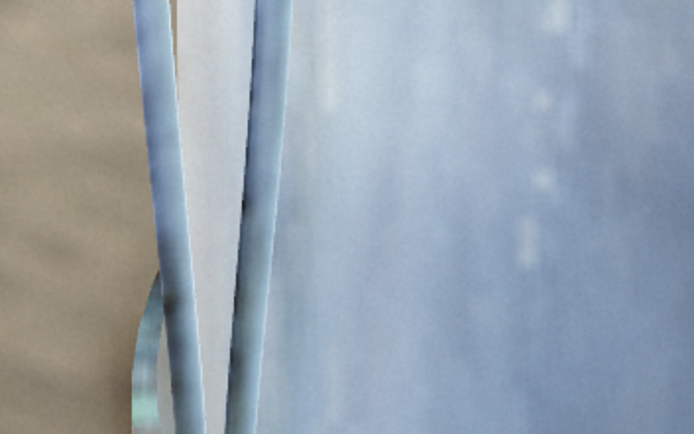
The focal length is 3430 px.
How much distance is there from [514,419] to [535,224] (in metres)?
0.04

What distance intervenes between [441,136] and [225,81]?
0.04 metres

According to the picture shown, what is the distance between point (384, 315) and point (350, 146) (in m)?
0.03

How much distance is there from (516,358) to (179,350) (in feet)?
0.19

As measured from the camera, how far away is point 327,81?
403 millimetres

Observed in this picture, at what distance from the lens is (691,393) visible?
431 mm

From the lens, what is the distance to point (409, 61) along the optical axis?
1.276ft

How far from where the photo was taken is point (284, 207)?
0.43 meters

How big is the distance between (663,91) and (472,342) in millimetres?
61

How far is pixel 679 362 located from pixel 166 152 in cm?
7.0

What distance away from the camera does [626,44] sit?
14.66 inches

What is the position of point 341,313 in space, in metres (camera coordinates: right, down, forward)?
(-0.001, 0.012, 0.440)

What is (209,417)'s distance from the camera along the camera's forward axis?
506 millimetres

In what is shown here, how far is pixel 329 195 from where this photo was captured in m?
0.42

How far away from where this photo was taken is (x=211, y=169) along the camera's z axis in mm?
453

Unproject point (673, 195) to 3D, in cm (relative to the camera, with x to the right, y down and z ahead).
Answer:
(3.8, -0.2, 39.5)

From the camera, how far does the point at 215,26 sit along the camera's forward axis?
425 mm

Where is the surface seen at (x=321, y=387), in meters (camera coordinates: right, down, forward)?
(-0.003, 0.023, 0.458)
